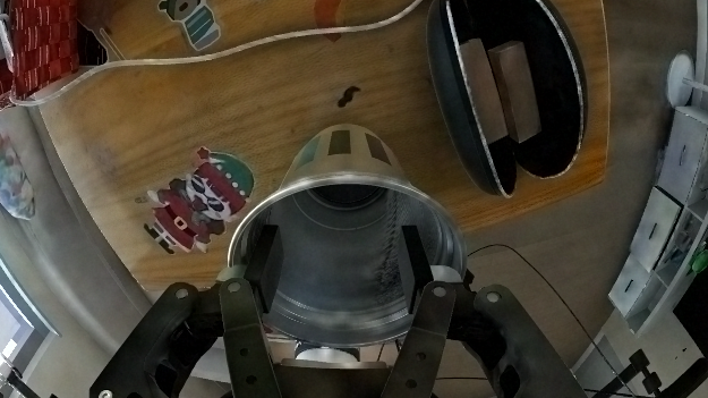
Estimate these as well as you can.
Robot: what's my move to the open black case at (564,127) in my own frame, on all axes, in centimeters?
I can touch the open black case at (564,127) with my fingertips by moving 17.5 centimetres right, 3.6 centimetres up and 7.4 centimetres forward.

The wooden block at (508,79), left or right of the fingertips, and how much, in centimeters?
The left-right offset of the wooden block at (508,79) with respect to the end effector is 11.7 centimetres right.

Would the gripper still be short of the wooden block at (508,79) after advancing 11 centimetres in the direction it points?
no

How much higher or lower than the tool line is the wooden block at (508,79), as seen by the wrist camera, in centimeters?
The up/down offset of the wooden block at (508,79) from the tool axis, in the gripper's own frame, is 6.8 centimetres up.

